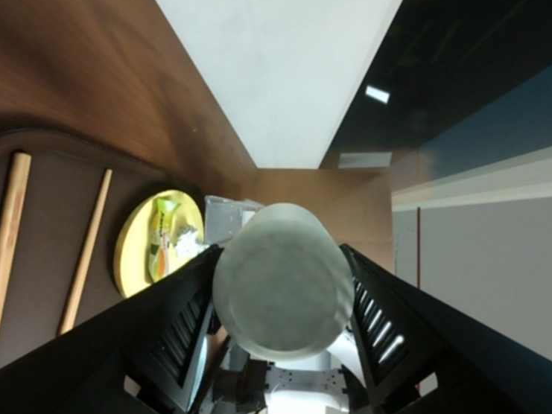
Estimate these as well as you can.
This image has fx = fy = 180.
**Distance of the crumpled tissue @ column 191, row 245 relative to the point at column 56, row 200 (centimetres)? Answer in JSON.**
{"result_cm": 19.1}

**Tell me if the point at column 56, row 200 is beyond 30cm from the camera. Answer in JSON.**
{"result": false}

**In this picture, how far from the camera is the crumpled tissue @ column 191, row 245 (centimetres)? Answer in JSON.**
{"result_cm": 32.4}

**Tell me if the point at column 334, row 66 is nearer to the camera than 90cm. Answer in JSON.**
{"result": true}

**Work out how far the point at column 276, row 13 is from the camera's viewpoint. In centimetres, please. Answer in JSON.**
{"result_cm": 28.1}

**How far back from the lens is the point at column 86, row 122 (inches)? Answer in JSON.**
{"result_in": 7.1}

